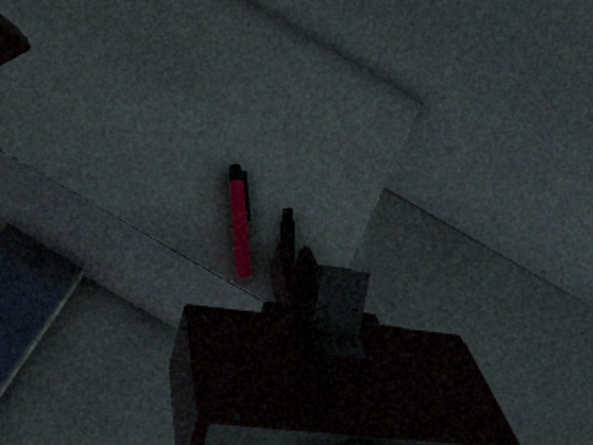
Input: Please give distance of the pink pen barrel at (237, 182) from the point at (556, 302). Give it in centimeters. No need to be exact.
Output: 36 centimeters
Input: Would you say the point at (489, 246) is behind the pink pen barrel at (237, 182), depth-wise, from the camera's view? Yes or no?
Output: yes
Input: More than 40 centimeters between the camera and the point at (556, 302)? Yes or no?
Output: yes
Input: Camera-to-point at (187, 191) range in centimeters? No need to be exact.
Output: 56 centimeters
